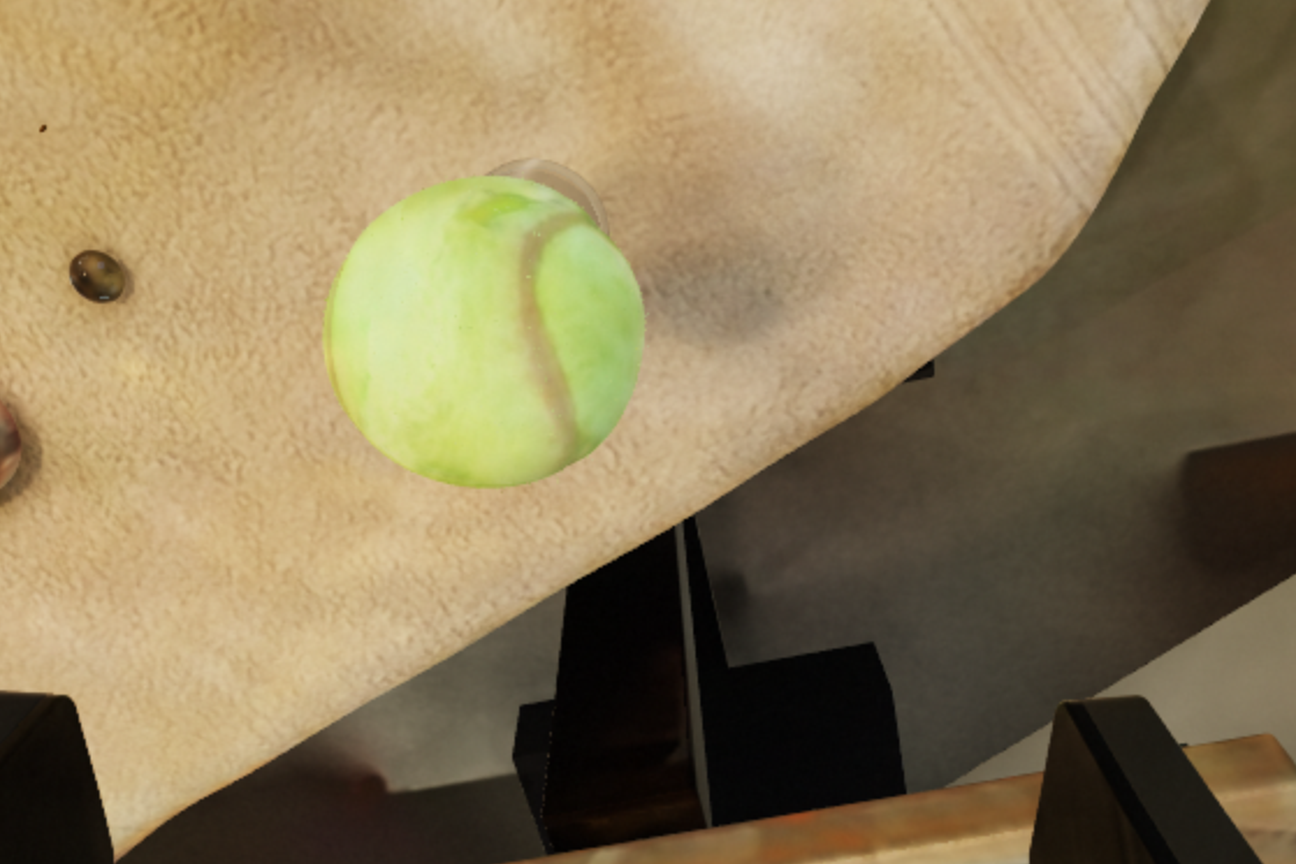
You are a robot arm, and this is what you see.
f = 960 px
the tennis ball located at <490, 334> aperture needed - 6.0 centimetres
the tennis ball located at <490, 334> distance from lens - 16.6 centimetres
